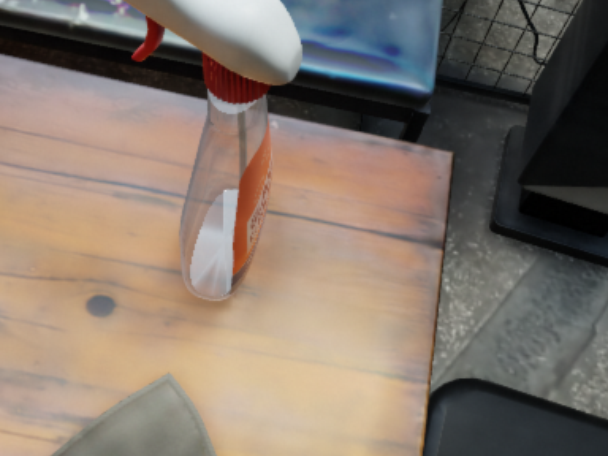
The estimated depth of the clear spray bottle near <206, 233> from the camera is 17 inches.
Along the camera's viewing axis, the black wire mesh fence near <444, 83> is 59 inches out.
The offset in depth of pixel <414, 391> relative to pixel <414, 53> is -17 inches.
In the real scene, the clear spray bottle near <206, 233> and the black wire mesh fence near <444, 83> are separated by 46 inches, point to point.
